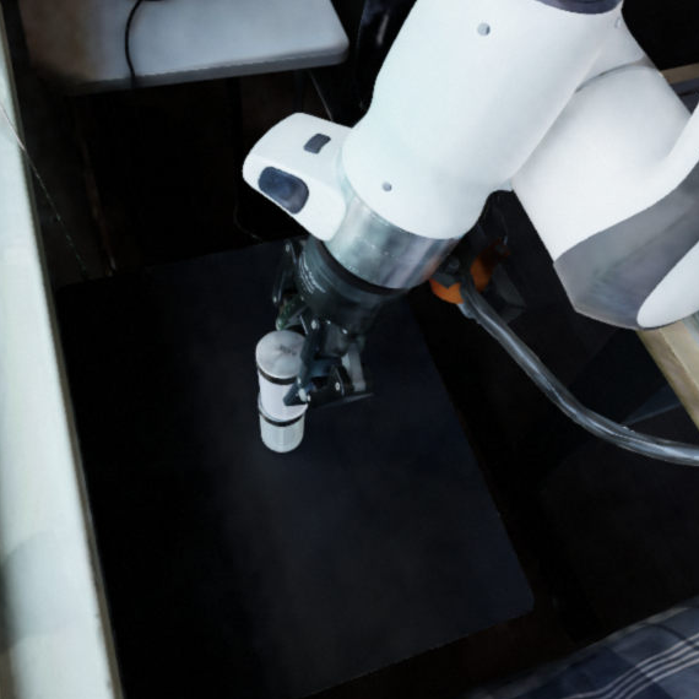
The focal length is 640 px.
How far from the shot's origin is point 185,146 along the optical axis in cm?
175.6

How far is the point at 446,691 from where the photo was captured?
3.807ft

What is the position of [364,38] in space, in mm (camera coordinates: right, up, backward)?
(19, 384, -803)

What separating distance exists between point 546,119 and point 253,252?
0.51m

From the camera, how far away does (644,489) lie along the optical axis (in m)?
1.38

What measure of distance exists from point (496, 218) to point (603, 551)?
1.08 metres

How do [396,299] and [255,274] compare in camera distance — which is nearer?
[396,299]

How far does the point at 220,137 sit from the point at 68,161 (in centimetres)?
55.2

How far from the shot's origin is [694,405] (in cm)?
62.1

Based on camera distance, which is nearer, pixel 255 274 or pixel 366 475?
pixel 366 475

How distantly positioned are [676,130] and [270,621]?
1.622 ft

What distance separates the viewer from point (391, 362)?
0.70 meters

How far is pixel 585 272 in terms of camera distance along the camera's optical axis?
31.8 cm

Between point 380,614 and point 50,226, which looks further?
point 50,226

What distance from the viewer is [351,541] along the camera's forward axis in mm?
609

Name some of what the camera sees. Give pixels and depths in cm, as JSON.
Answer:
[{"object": "container", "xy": [266, 389], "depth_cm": 51.8}, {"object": "cord", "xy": [81, 266], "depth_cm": 72.2}]

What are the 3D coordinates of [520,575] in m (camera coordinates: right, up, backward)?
(0.166, -0.219, -0.605)

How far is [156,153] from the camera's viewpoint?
170.5cm
